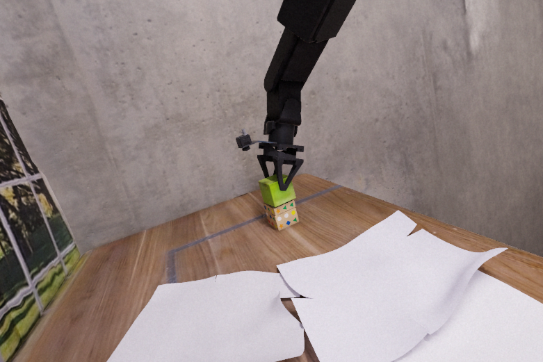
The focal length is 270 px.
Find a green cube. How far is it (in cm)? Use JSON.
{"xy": [272, 188], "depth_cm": 59.0}
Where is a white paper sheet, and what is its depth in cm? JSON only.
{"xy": [378, 288], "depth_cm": 36.6}
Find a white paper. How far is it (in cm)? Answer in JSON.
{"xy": [204, 340], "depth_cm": 36.5}
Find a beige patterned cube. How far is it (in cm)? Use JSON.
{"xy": [286, 219], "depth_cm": 61.5}
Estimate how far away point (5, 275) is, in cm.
48.3
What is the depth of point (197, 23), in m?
0.840
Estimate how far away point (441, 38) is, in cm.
110.5
